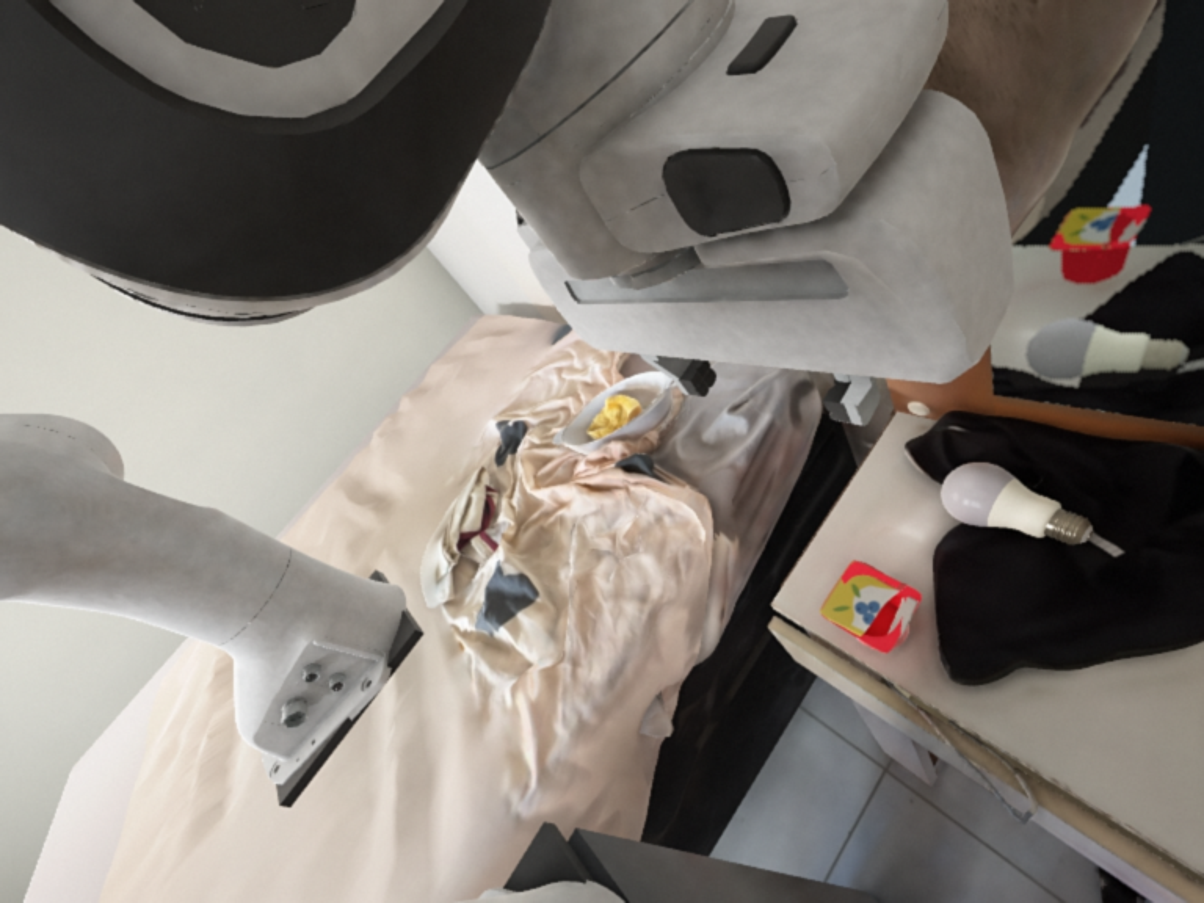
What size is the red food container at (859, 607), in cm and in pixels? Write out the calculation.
Real span ≈ 6.4 cm
Edge pixels: (855, 637), (888, 575)
Apparent span = sqrt((888 - 855)^2 + (637 - 575)^2) = 70 px
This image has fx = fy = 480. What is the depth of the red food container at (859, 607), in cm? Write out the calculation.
Depth = focal length * real span / apparent span = 480 * 6.4 / 70 = 43.9 cm
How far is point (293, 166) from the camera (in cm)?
7.2
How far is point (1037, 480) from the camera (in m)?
0.446
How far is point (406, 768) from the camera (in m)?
0.648
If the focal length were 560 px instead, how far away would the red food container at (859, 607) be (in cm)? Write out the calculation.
Depth = focal length * real span / apparent span = 560 * 6.4 / 70 = 51.2 cm
